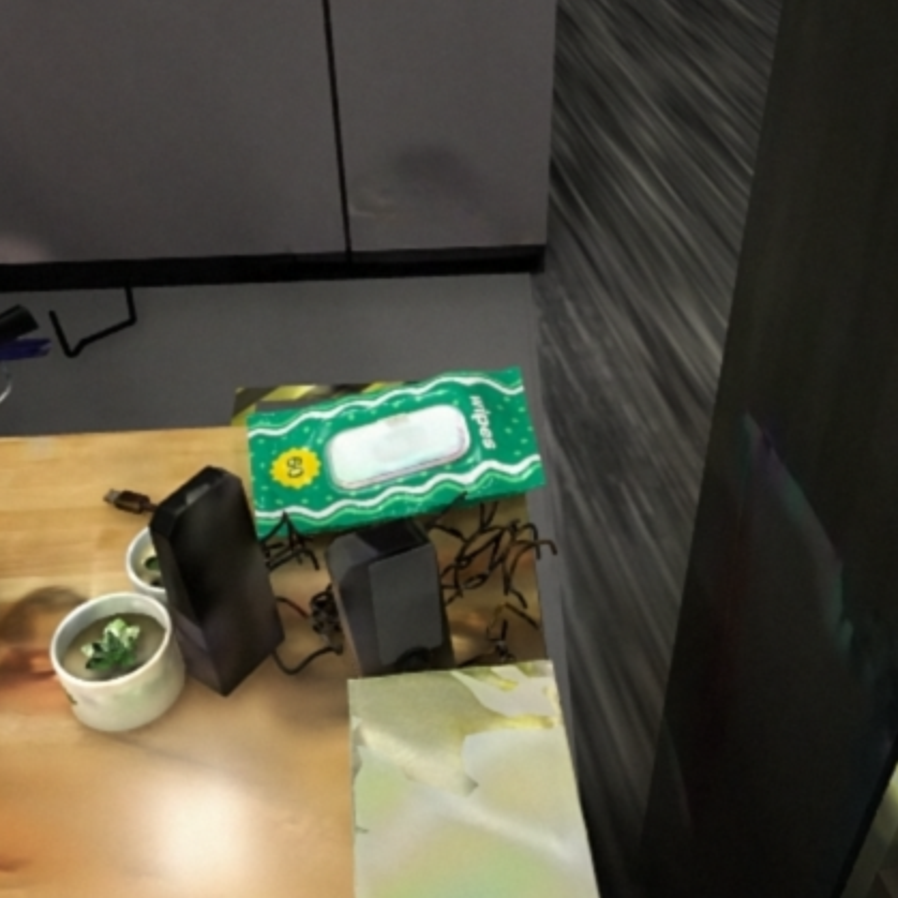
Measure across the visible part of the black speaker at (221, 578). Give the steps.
Real size ~ 7.2 cm
Edge pixels: (167, 594), (265, 567)
Apparent size = sqrt((265 - 167)**2 + (594 - 567)**2) = 102 px
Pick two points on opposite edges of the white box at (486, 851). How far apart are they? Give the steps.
Real size ~ 11.2 cm
Edge pixels: (353, 856), (588, 848)
Apparent size = sqrt((588 - 353)**2 + (856 - 848)**2) = 235 px
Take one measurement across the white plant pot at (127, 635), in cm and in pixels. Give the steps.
Real size ~ 9.6 cm
Edge pixels: (97, 598), (139, 726)
Apparent size = sqrt((139 - 97)**2 + (726 - 598)**2) = 135 px
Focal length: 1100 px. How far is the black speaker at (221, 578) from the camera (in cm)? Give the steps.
Distance = focal length * real size / apparent size = 1100 * 7.2 / 102 = 77.6 cm
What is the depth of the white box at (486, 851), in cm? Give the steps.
Distance = focal length * real size / apparent size = 1100 * 11.2 / 235 = 52.4 cm
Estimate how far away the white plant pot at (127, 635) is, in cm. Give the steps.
Distance = focal length * real size / apparent size = 1100 * 9.6 / 135 = 78.2 cm
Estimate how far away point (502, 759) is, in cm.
56.4
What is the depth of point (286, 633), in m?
0.826
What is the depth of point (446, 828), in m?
0.535
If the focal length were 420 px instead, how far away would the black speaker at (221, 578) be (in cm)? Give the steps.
Distance = focal length * real size / apparent size = 420 * 7.2 / 102 = 29.6 cm
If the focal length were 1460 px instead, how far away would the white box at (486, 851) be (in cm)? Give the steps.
Distance = focal length * real size / apparent size = 1460 * 11.2 / 235 = 69.6 cm
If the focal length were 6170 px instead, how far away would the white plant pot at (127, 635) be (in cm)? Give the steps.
Distance = focal length * real size / apparent size = 6170 * 9.6 / 135 = 438.8 cm
